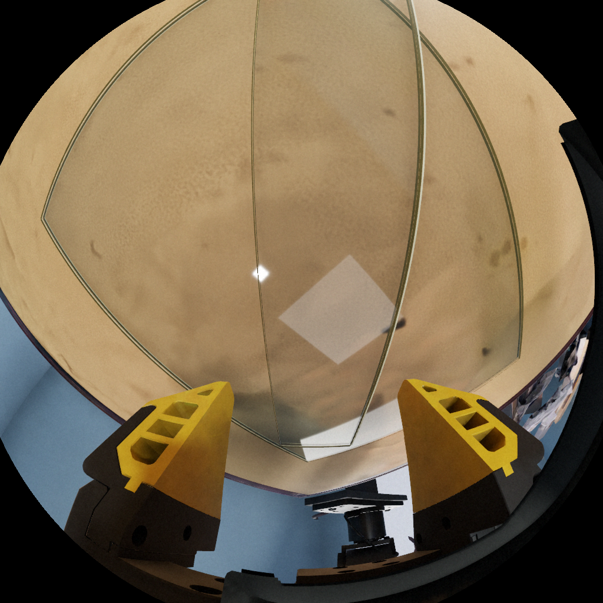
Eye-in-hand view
* **direct distance the point at [340, 503]–the clear glass strip near [353, 73]:** 0.394 m
* **the point at [375, 484] distance from lens:** 0.303 m
* **distance camera to the clear glass strip near [353, 73]:** 0.043 m
* **distance from camera to the point at [366, 524]:** 0.221 m
* **the point at [366, 524] to the point at [466, 408] dist:** 0.345 m
* **the point at [466, 408] or the point at [342, 549] farther away:** the point at [342, 549]
